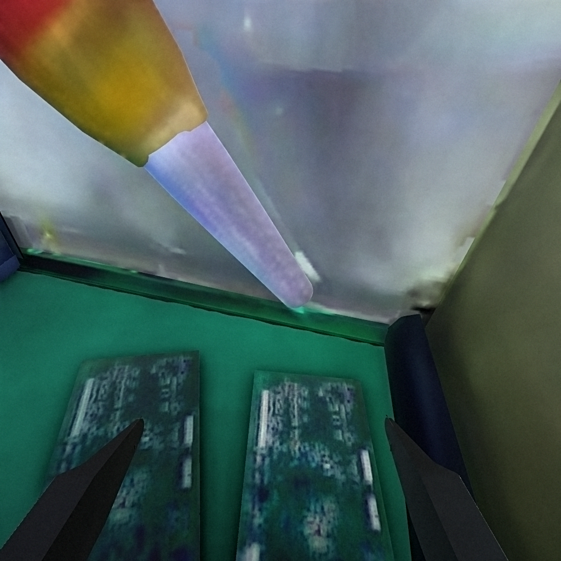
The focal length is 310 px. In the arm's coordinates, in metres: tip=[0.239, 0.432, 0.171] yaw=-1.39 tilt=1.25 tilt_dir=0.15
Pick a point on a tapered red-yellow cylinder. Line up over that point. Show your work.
Tapered red-yellow cylinder: pixel (126, 63)
Spot straight below the gripper: (252, 494)
Error right in the picture ~ -0.066 m
Error up in the picture ~ 0.065 m
Picture right, in the arm's axes = (cos(yaw), sin(yaw)) = (cos(-1.39), sin(-1.39)) = (0.180, -0.984)
Picture up, in the arm's axes = (-sin(yaw), cos(yaw)) = (0.984, 0.180)
Move = error right * picture right + error up * picture up = -0.066 * (0.180, -0.984) + 0.065 * (0.984, 0.180) = (0.052, 0.077) m
Goal = tip + move = (0.239, 0.432) + (0.052, 0.077) = (0.291, 0.509) m
Length of the move = sqrt(0.052**2 + 0.077**2) = 0.093 m
Lined up before the move (within 0.02 m)? 0.093 >= 0.02, so no
